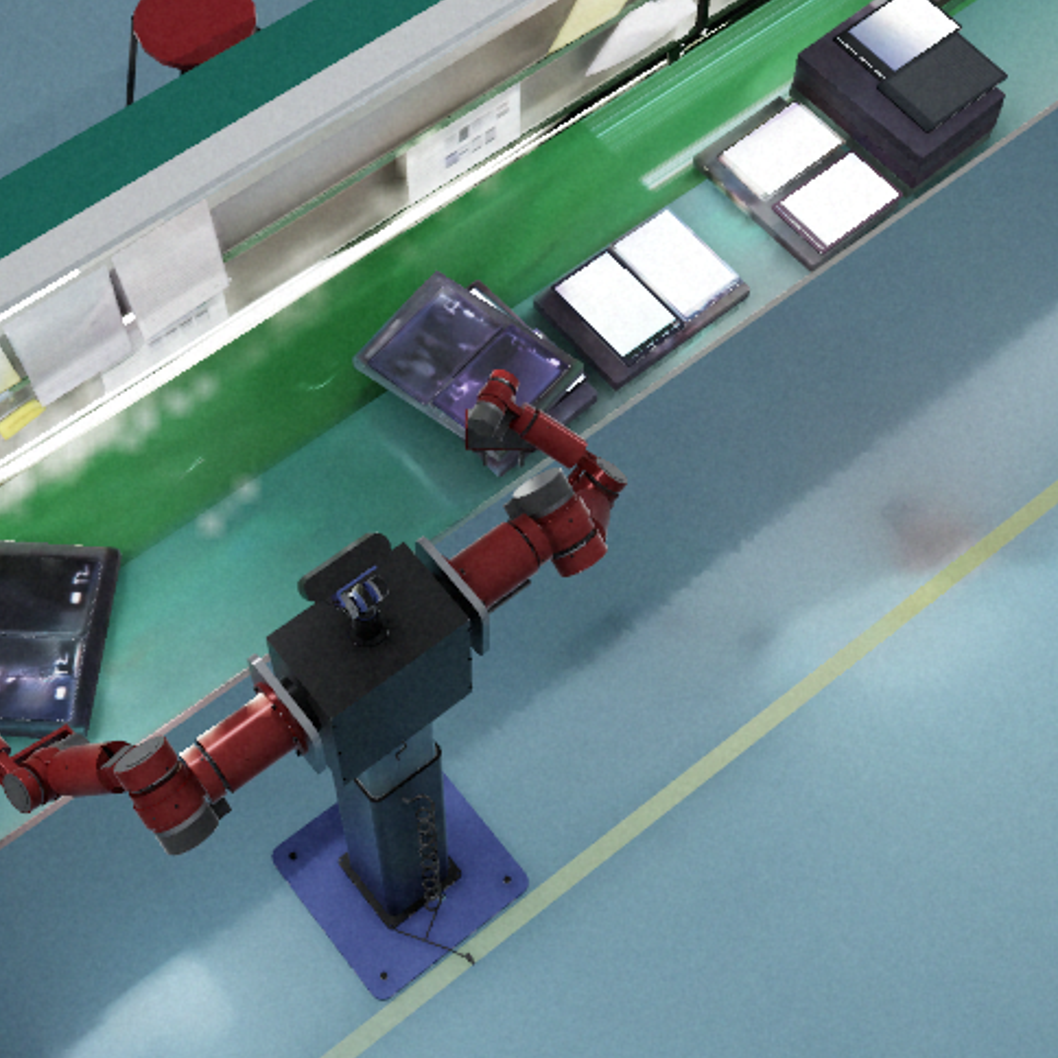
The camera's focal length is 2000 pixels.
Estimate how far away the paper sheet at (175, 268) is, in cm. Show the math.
True span: about 21.0 cm
Endpoints: (127, 299), (218, 242)
Span in the image = sqrt((218 - 127)^2 + (299 - 242)^2) = 107 px
Distance from the camera = focal length * true span / span in the image = 2000 * 21.0 / 107 = 392.5 cm
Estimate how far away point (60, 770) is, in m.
3.308
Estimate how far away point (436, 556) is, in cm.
335.9
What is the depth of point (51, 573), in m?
3.861
